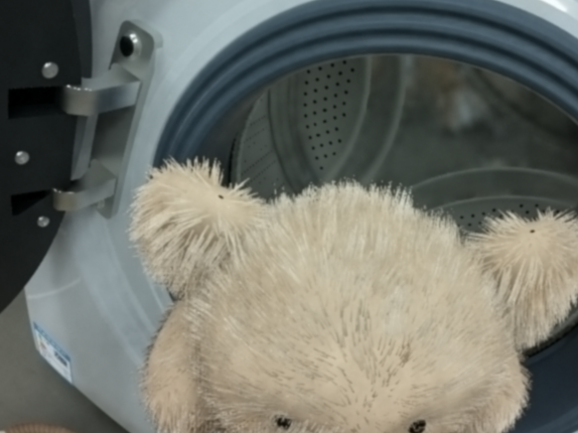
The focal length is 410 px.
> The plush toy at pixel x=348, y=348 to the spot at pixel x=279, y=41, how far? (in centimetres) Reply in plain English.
As the crow flies, the plush toy at pixel x=348, y=348 to the spot at pixel x=279, y=41 is 13.4 cm.
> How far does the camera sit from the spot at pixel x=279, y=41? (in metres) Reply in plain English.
The spot at pixel x=279, y=41 appears at a camera distance of 0.170 m.
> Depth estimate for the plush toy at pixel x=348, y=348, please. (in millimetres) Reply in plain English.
The camera is separated from the plush toy at pixel x=348, y=348 by 93 mm.
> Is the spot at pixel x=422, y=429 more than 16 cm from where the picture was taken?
No.
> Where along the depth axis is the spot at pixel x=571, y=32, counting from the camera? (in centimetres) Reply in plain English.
Seen from the camera, the spot at pixel x=571, y=32 lies at a depth of 12.6 cm.
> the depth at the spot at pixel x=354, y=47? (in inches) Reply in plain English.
The spot at pixel x=354, y=47 has a depth from the camera of 6.2 in.
